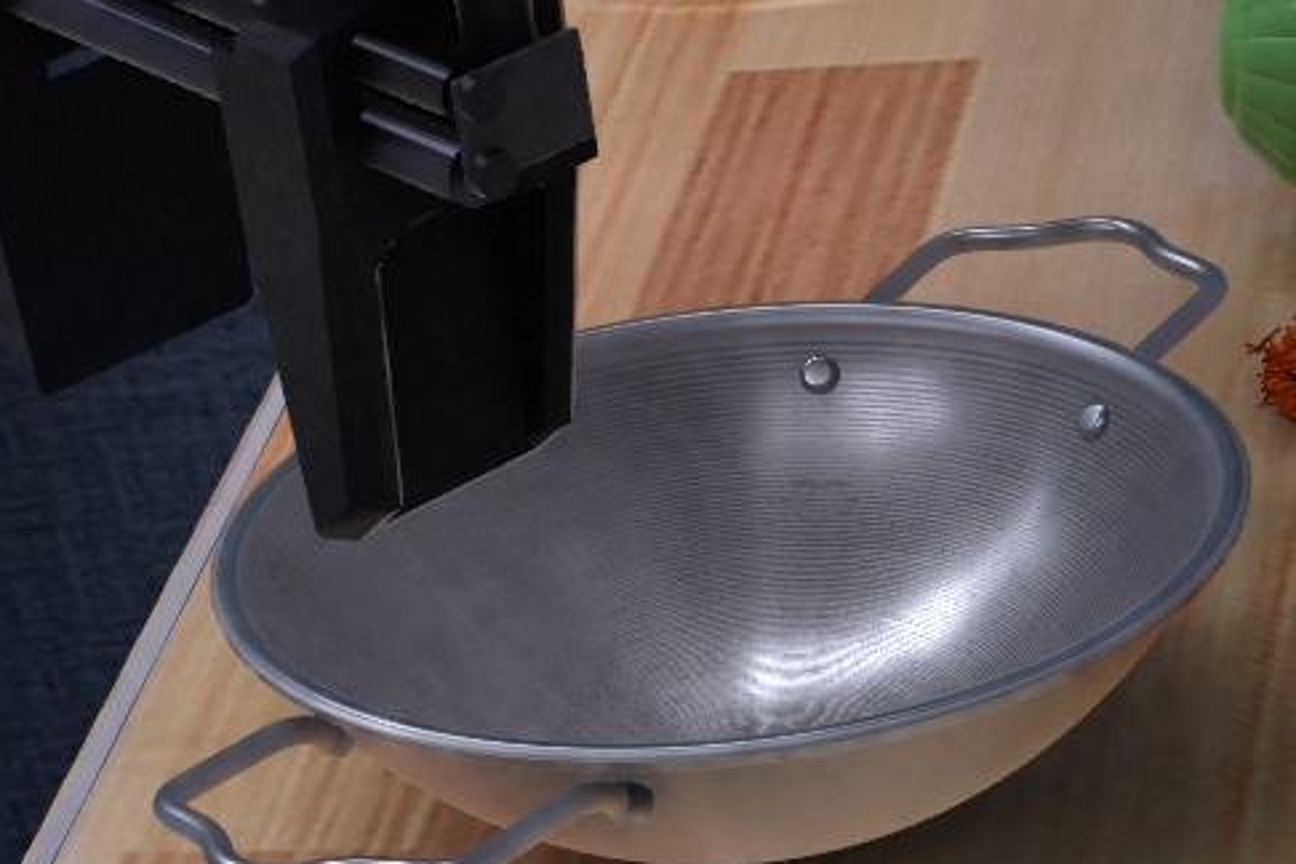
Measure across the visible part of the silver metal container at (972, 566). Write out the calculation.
True span ≈ 9.7 cm
Edge pixels: (290, 701), (1244, 446)
Apparent span = √((1244 − 290)² + (701 − 446)²) = 987 px
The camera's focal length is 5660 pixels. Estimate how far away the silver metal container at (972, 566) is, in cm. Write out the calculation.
Distance from the camera = focal length × true span / apparent span = 5660 × 9.7 / 987 = 55.6 cm
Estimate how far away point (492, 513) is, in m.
0.585
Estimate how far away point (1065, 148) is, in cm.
69.1
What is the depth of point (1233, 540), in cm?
53.0
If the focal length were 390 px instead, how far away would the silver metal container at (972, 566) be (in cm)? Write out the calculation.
Distance from the camera = focal length × true span / apparent span = 390 × 9.7 / 987 = 3.8 cm
